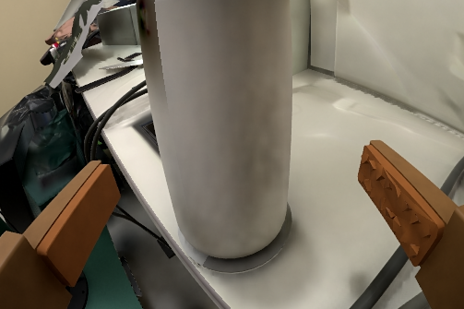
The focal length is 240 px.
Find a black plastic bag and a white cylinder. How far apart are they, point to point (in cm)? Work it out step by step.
Black plastic bag: at (14, 119), depth ≈ 67.4 cm
White cylinder: at (229, 70), depth ≈ 5.2 cm
Difference in the image plane ≈ 80.5 cm
Depth difference = 67.4 - 5.2 = 62.2 cm
Total distance = √(difference in the image plane² + depth difference²) = √(80.5² + 62.2²) = 101.7 cm
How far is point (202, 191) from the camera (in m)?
0.072
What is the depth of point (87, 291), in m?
0.523
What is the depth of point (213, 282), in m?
0.091
